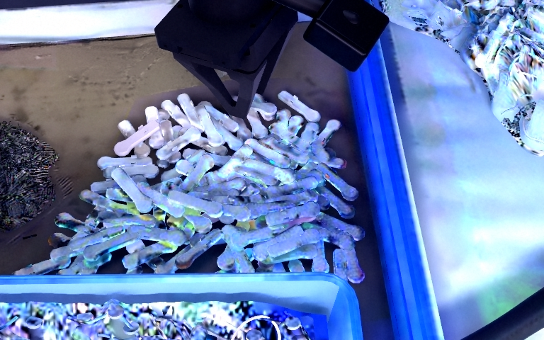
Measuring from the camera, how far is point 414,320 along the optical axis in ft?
1.510

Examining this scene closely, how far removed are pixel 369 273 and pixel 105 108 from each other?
242 millimetres

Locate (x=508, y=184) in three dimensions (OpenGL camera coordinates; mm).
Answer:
(178, -11, -614)

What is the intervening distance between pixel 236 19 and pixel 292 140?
125 mm

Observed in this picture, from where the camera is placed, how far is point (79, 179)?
599 millimetres

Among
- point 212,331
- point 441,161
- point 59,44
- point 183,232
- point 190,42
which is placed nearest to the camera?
point 212,331

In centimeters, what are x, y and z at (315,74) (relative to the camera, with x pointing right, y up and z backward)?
(3.6, 8.0, -67.7)

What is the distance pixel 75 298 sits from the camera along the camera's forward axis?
1.563ft

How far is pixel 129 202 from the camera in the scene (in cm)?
58.6

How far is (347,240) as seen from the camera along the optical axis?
580mm

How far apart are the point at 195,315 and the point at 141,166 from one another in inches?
6.65

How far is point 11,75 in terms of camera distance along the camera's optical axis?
650 mm

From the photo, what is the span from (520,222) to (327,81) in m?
0.193

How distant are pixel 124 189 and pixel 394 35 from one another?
0.273 m

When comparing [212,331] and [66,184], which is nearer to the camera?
[212,331]

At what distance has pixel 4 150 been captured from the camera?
1.971ft

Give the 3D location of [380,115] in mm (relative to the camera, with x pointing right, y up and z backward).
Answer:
(71, 36, -534)

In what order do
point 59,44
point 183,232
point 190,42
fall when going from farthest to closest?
point 59,44, point 183,232, point 190,42

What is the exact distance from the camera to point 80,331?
461 millimetres

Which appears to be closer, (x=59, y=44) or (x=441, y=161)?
(x=441, y=161)

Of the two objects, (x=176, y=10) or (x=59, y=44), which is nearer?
(x=176, y=10)

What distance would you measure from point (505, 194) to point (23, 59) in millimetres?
395

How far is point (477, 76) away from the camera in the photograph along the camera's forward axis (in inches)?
26.57
